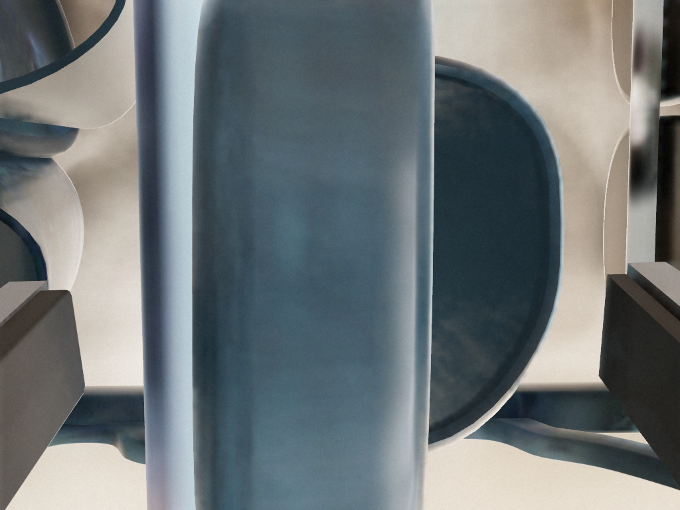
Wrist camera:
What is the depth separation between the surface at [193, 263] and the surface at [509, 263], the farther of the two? 14.7 centimeters
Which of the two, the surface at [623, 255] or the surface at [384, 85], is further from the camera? the surface at [623, 255]
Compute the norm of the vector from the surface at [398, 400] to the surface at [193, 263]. 2.4 centimeters
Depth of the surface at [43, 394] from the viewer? 7.1 centimeters
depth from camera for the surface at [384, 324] 7.2 centimeters
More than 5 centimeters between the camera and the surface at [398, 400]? yes
